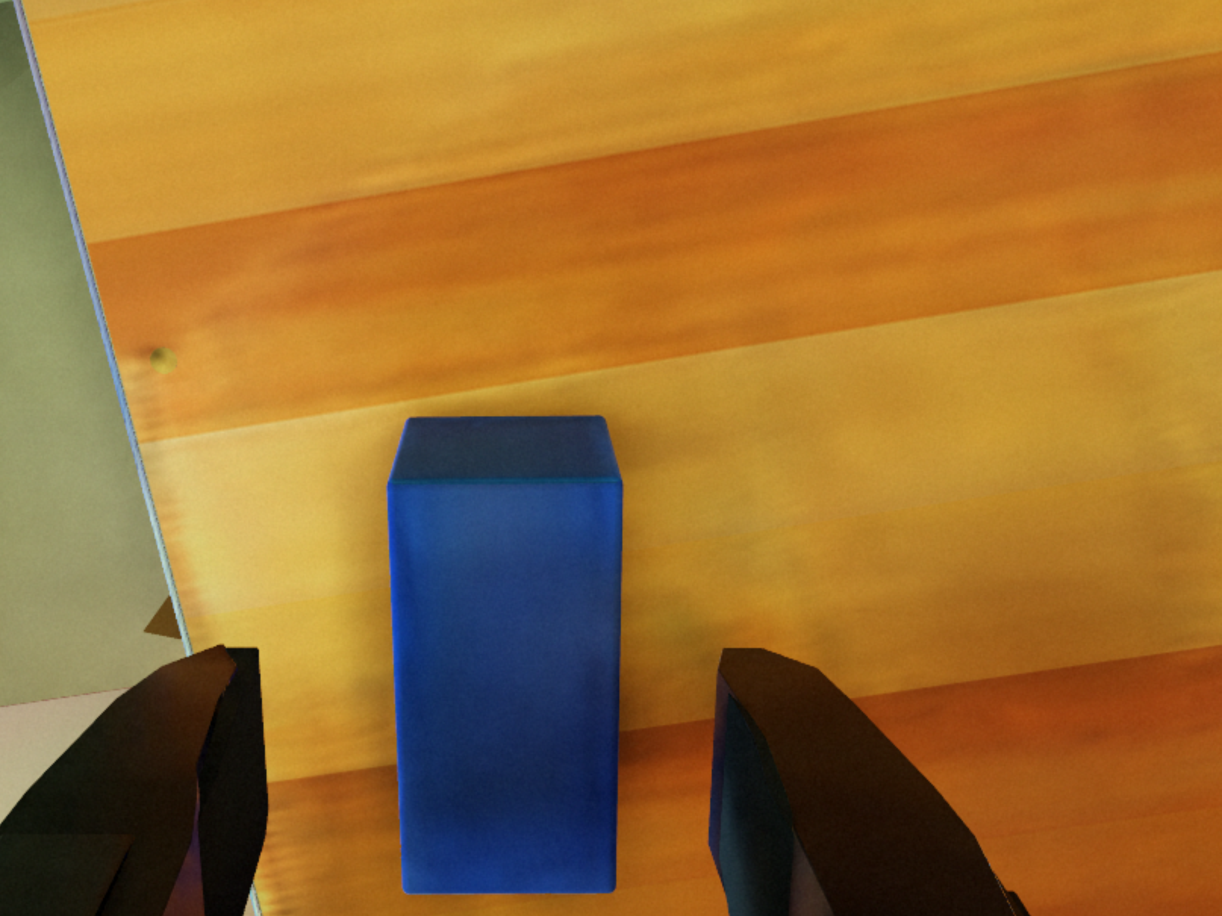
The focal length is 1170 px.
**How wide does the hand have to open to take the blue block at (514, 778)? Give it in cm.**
2.9 centimetres

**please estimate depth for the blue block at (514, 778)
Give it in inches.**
6.1 inches

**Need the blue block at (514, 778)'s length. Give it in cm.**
6.5 centimetres

